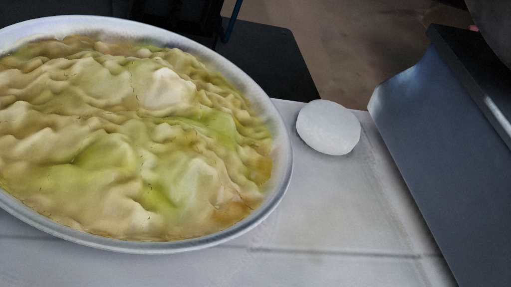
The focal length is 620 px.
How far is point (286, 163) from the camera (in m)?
0.35
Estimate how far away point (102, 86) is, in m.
0.34
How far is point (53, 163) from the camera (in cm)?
29.4
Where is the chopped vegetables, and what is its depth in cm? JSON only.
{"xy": [134, 133], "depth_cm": 30.9}
